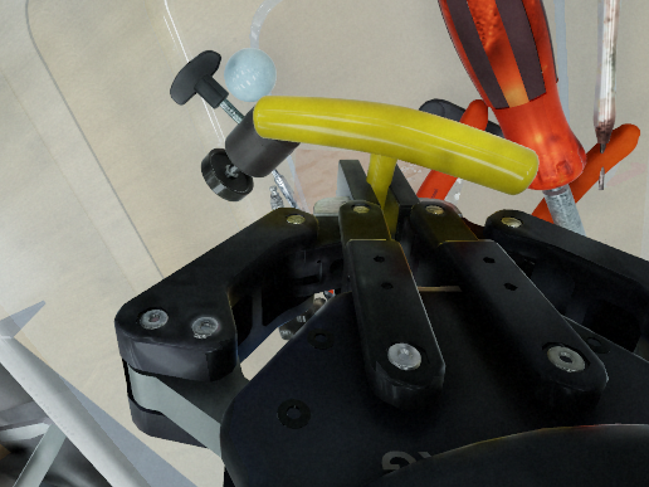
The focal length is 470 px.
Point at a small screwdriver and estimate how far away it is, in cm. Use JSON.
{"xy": [603, 117], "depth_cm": 18.8}
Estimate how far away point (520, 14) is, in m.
0.161
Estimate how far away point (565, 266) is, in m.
0.110
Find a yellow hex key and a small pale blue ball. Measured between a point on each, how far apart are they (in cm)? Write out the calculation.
Yellow hex key: pixel (474, 150), depth ≈ 12.7 cm
Small pale blue ball: pixel (248, 82), depth ≈ 20.6 cm
Gap in the image plane ≈ 7.4 cm
Depth gap = 20.6 − 12.7 = 7.9 cm
Distance = √(gap in the image plane² + depth gap²) = √(7.4² + 7.9²) = 10.8 cm
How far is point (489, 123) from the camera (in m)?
0.210
